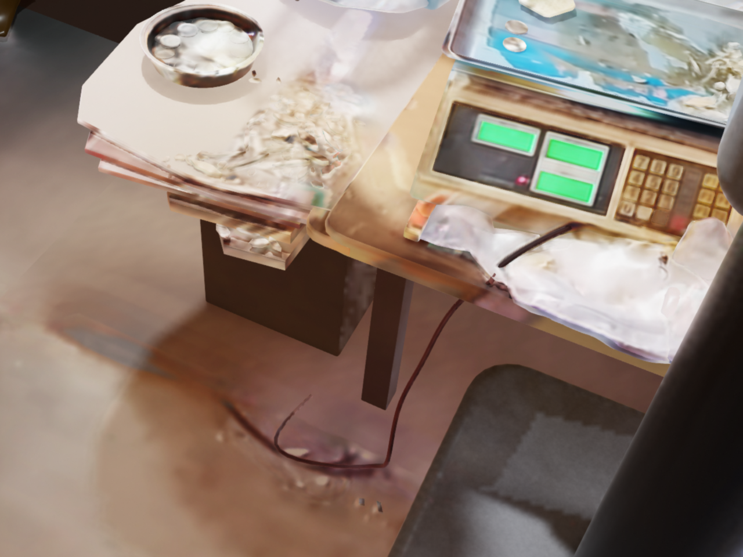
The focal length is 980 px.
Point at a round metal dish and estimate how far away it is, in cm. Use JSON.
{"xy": [236, 18], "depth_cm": 123.5}
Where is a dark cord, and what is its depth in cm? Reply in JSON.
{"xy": [278, 431], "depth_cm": 137.4}
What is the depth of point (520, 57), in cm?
101.8
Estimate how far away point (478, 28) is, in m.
1.044
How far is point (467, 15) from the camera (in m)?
1.053
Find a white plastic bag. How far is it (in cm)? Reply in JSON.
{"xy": [606, 272], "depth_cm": 97.7}
